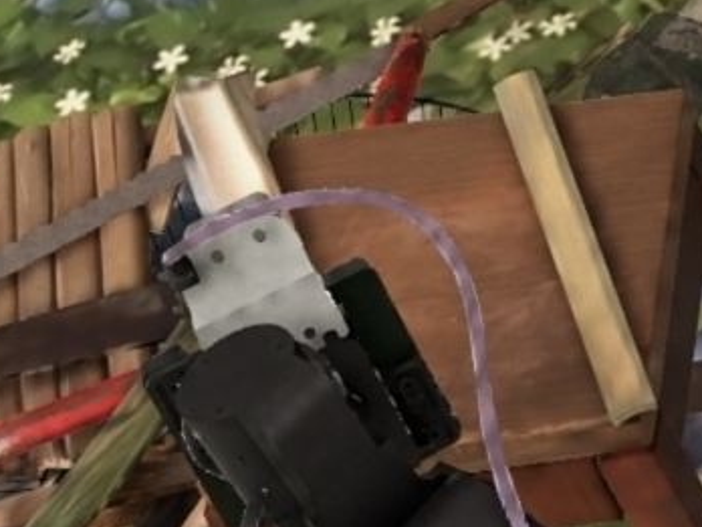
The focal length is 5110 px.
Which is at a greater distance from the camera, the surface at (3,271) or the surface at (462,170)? surface at (3,271)
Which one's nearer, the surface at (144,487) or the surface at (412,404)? surface at (412,404)
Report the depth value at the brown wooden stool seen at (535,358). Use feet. 7.8
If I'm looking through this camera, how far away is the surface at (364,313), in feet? 7.4
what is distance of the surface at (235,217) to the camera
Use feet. 7.0
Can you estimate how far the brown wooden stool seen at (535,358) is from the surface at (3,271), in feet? 2.3
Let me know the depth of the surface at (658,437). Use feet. 7.6
